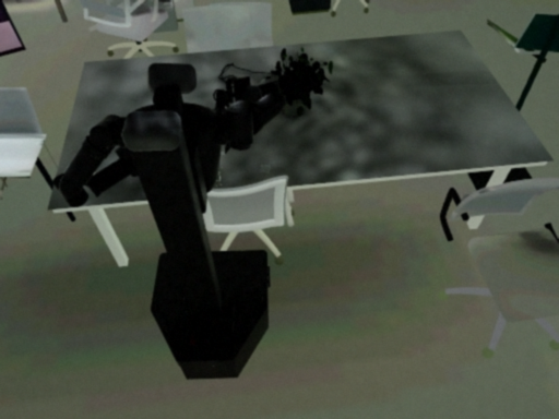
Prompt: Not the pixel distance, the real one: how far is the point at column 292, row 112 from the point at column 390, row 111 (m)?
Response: 0.54 m.

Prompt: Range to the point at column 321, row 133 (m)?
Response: 2.34 m.

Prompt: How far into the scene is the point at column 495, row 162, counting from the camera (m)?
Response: 2.20 m.

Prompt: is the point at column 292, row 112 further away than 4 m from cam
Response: No.

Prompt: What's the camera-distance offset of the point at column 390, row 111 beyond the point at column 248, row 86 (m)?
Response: 0.53 m.

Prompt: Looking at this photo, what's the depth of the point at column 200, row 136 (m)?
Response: 1.46 m.

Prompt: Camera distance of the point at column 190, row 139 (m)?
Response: 1.46 m.

